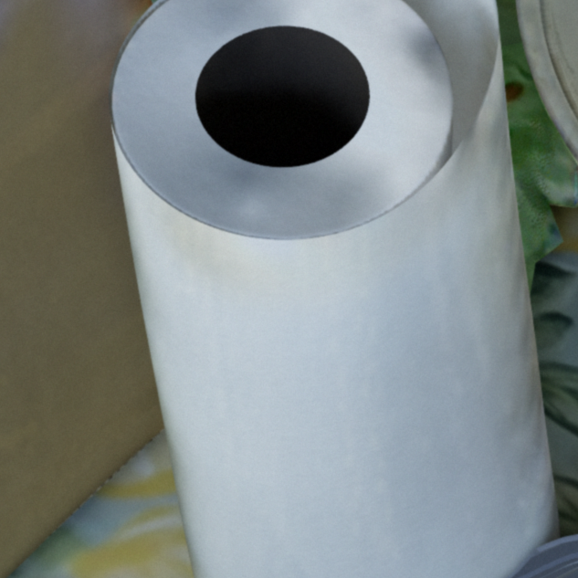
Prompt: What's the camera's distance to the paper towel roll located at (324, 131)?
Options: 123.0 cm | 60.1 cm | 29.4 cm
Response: 60.1 cm

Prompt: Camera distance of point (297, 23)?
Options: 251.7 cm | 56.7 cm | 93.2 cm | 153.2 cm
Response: 56.7 cm

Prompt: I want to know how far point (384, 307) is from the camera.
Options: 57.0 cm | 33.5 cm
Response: 57.0 cm

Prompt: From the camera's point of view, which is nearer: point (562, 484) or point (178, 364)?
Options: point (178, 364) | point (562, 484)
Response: point (178, 364)

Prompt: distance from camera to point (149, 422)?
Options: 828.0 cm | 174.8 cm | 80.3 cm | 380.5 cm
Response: 80.3 cm

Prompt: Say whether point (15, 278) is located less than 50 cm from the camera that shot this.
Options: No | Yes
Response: No

